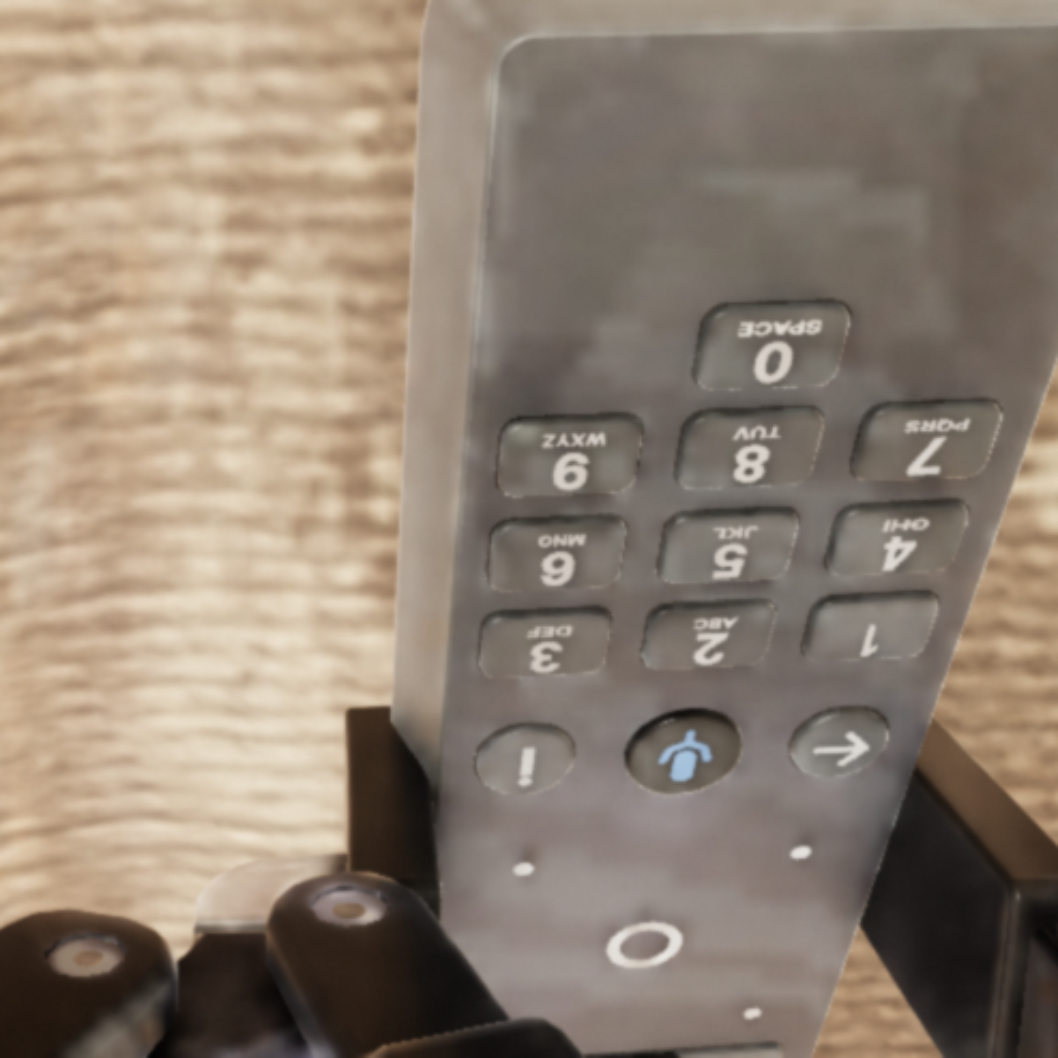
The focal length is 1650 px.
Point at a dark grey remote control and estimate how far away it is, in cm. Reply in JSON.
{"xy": [692, 280], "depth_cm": 11.2}
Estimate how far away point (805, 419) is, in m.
0.12
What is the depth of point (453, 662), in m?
0.13
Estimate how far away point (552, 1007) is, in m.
0.17
